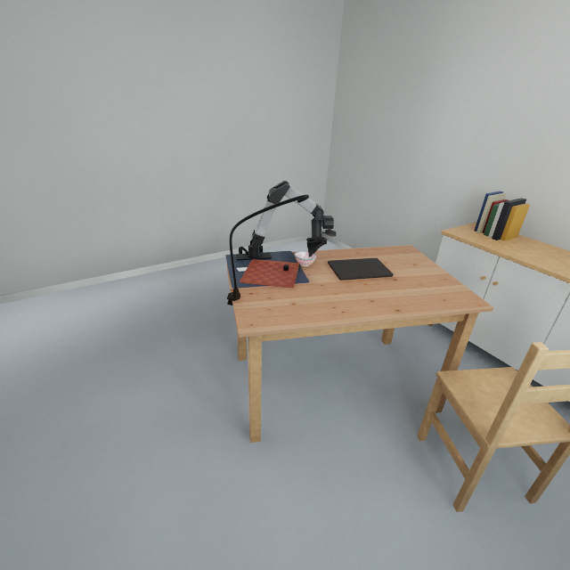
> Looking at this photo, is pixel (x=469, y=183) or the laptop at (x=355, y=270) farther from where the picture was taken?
pixel (x=469, y=183)
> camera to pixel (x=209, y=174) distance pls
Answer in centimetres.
325
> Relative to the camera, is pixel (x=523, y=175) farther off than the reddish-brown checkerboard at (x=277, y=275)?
yes
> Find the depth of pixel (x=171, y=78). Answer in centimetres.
275
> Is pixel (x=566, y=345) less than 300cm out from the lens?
yes
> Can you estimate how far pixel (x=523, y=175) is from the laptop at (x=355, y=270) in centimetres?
141
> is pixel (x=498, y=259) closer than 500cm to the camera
yes
